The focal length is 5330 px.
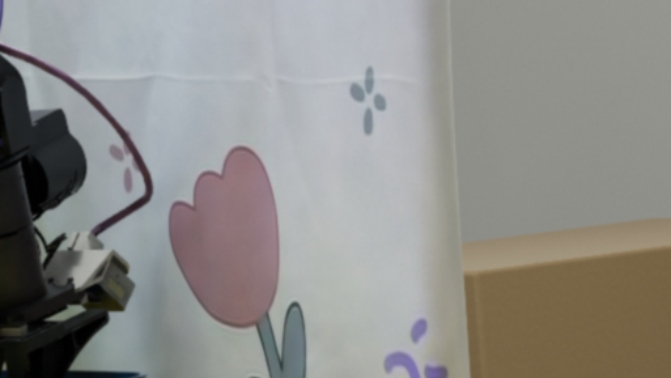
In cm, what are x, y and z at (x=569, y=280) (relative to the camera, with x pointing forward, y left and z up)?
(563.5, -24.7, -9.7)

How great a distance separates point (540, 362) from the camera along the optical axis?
561.3cm

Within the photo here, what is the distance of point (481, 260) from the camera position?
572.6 centimetres

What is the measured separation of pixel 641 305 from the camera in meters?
5.687

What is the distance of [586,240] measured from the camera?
5.924 m

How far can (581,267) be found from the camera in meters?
5.644

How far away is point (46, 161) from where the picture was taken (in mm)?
4021

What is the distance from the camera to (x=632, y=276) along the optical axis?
223.66 inches

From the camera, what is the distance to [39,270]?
3998mm

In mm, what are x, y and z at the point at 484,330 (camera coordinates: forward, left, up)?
(5573, -156, -148)

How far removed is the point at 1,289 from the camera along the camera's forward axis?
156.75 inches
